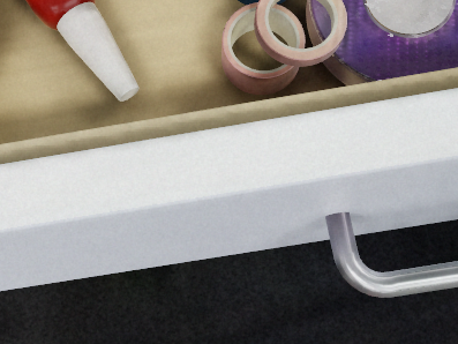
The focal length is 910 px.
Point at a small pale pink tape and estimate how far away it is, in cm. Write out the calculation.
Location: (317, 53)
Edge pixels: (259, 1), (341, 42)
Size in the image = √((341 - 259)² + (42 - 1)²) = 92 px
Actual size ≈ 3.3 cm
Depth = focal length · actual size / size in the image = 910 · 3.3 / 92 = 32.6 cm
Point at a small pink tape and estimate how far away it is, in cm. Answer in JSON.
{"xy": [237, 23], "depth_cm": 34.9}
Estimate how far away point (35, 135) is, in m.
0.366
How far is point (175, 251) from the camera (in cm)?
34.0
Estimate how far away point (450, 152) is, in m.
0.241
